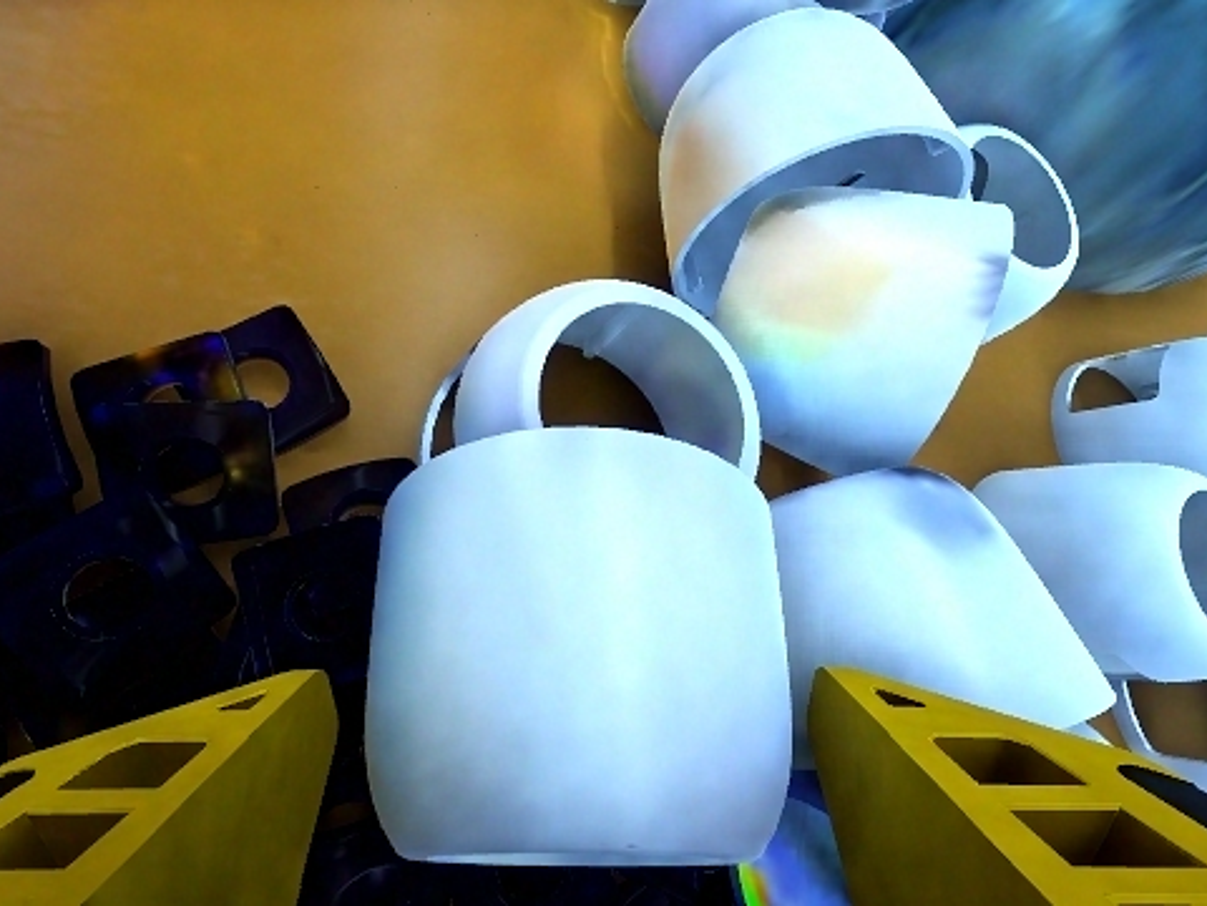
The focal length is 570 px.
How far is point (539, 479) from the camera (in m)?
0.07
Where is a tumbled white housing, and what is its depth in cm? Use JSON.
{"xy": [861, 303], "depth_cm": 10.6}
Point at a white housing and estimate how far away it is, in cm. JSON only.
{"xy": [577, 685], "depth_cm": 6.0}
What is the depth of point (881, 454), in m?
0.11
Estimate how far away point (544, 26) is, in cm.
16.9
